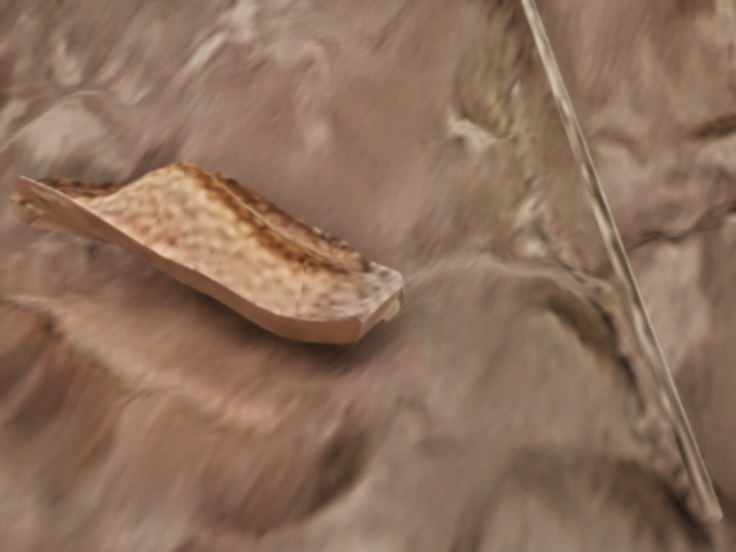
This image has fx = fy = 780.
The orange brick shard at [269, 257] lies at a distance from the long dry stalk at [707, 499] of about 3.4 in.
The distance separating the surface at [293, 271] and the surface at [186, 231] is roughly 0.9 in.
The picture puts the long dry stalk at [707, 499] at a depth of 4.7 in.
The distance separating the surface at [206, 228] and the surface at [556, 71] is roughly 3.7 in.
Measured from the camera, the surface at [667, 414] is 5.1 in away.
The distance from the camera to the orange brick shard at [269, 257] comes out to 5.9 in.
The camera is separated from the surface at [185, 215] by 5.9 in.
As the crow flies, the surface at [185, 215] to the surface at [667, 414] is 3.7 in.
